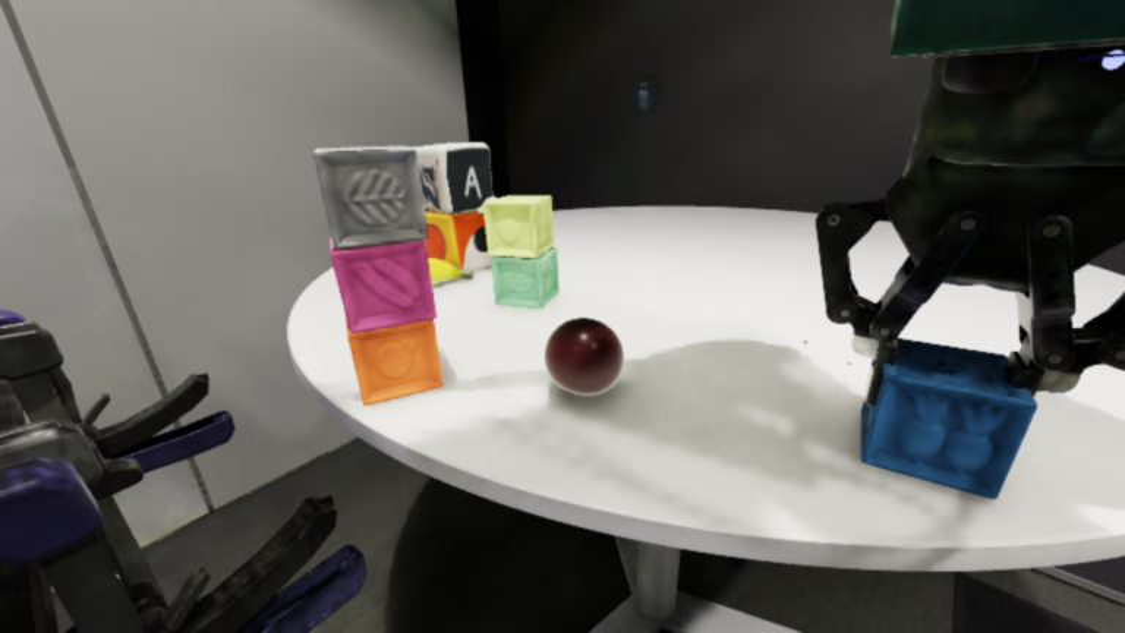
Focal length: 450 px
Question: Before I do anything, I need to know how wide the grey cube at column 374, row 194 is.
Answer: 5.4 centimetres

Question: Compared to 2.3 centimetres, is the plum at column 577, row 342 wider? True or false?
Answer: true

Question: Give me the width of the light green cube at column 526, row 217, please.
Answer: 7.4 centimetres

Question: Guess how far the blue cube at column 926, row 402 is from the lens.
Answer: 21.5 centimetres

